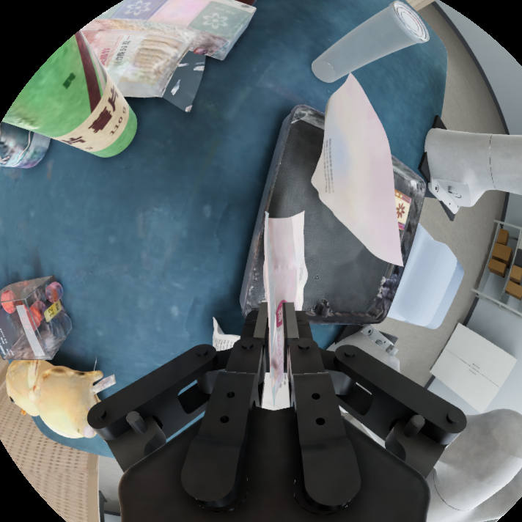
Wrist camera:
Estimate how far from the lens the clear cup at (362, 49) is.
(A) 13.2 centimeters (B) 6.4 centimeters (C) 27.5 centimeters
A
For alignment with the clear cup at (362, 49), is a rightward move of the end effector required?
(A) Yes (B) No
A
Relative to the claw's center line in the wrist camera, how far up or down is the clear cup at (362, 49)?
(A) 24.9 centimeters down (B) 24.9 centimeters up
B
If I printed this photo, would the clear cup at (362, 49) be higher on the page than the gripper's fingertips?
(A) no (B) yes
B
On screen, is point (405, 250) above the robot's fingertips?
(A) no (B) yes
B
